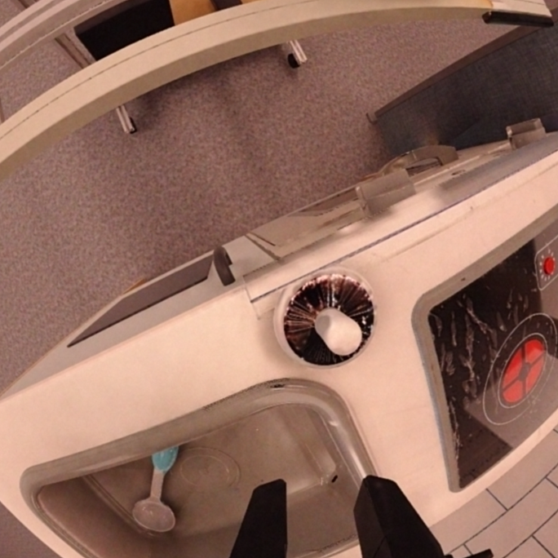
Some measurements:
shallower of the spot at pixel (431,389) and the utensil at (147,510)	The spot at pixel (431,389).
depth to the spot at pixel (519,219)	16.4cm.
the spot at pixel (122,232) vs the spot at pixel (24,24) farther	The spot at pixel (122,232).
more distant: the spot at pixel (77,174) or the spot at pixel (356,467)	The spot at pixel (77,174).
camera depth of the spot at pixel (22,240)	66.8cm.
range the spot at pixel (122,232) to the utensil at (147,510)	64.8cm.
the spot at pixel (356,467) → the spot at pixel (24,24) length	32.5cm.
